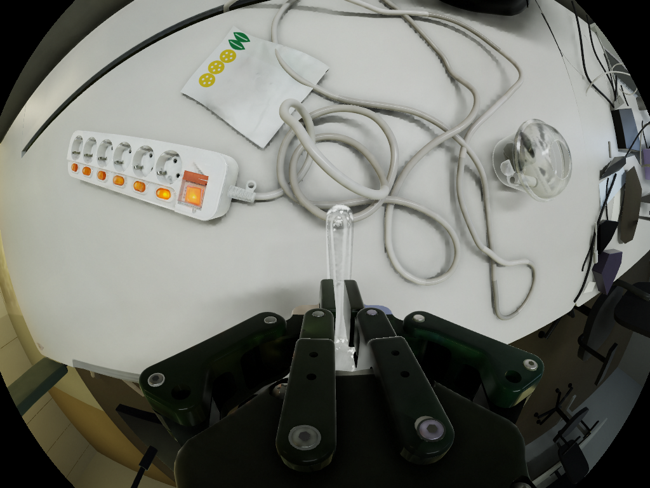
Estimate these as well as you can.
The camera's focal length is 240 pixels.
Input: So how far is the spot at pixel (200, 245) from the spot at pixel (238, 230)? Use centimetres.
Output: 5.6
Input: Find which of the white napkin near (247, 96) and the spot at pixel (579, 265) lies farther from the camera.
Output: spot at pixel (579, 265)
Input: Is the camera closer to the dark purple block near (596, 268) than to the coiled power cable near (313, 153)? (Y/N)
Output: N.
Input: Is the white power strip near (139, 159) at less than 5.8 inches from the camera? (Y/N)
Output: N.
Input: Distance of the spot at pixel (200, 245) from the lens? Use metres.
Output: 0.275
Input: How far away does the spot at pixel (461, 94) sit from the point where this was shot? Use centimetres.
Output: 23.6
